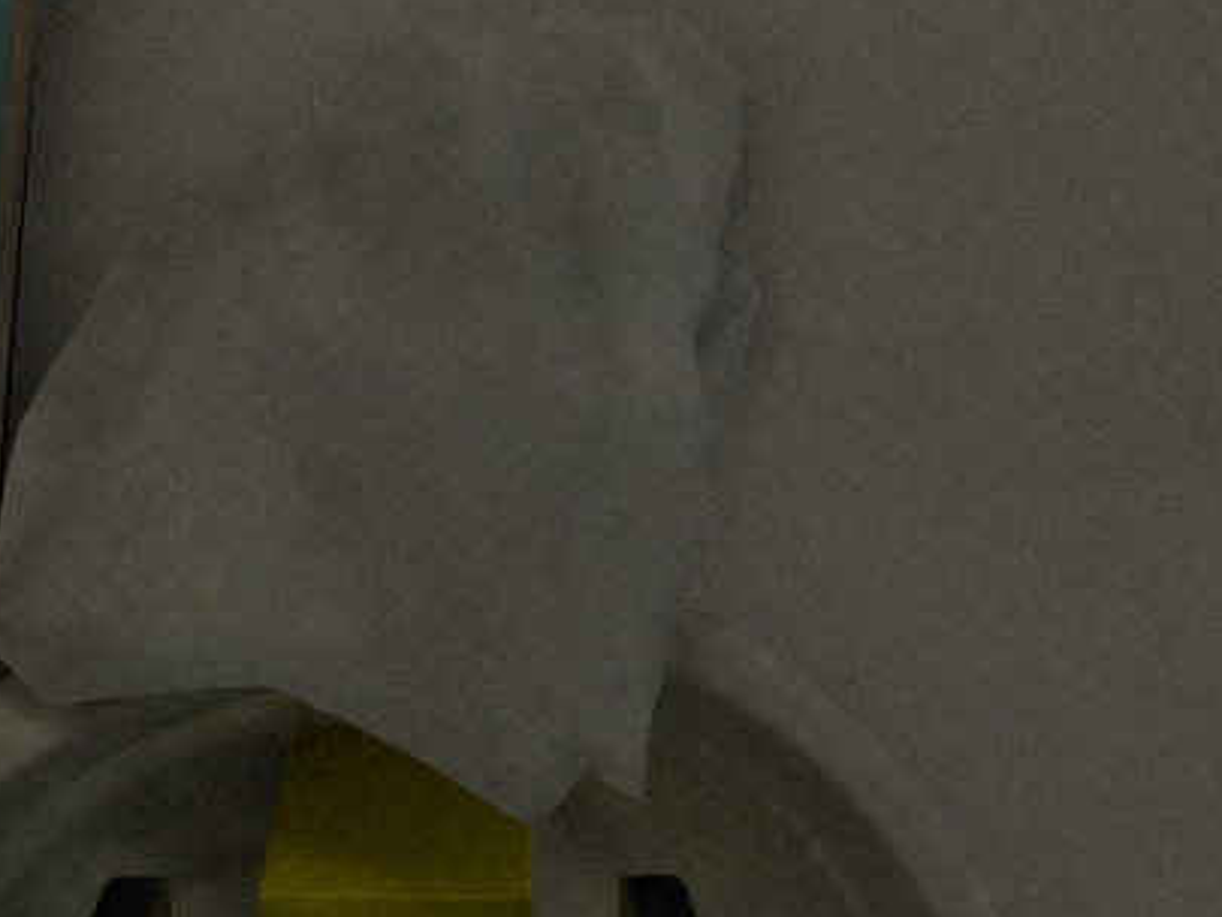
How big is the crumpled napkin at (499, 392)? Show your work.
Physical size ~ 6.5 cm
Opposite edges: (97, 291), (720, 448)
Size in pixels = sqrt((720 - 97)**2 + (448 - 291)**2) = 642 px
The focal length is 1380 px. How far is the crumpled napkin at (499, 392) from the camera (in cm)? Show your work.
Distance = focal length * physical size / size in pixels = 1380 * 6.5 / 642 = 14.0 cm
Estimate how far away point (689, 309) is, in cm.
16.1
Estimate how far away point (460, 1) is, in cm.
21.1
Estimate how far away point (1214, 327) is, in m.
0.250
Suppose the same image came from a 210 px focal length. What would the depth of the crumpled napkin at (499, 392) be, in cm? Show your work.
Distance = focal length * physical size / size in pixels = 210 * 6.5 / 642 = 2.1 cm
